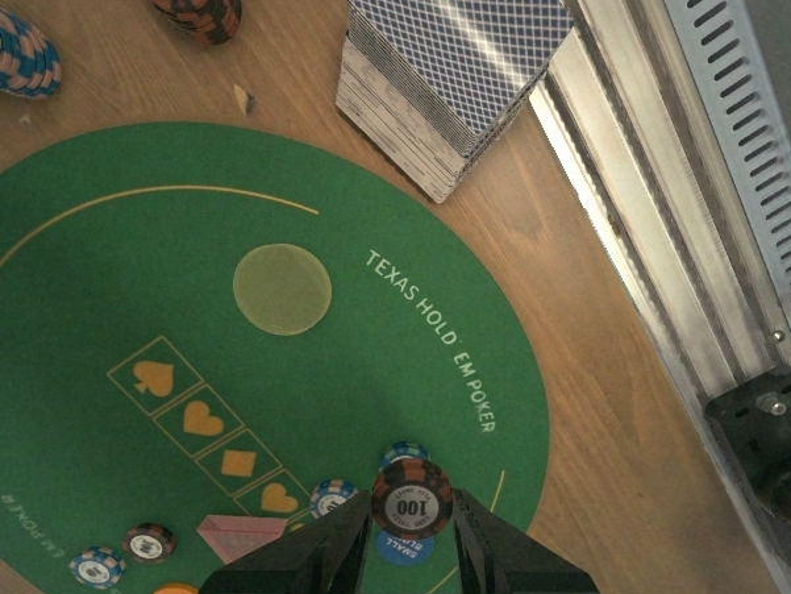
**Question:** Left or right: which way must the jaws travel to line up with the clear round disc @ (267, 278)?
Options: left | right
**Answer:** left

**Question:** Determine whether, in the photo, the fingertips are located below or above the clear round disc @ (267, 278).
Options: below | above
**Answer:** below

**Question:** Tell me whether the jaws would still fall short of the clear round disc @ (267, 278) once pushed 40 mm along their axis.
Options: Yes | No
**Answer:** No

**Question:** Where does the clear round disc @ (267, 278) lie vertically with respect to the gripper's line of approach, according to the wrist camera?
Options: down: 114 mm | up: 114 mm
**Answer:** up: 114 mm

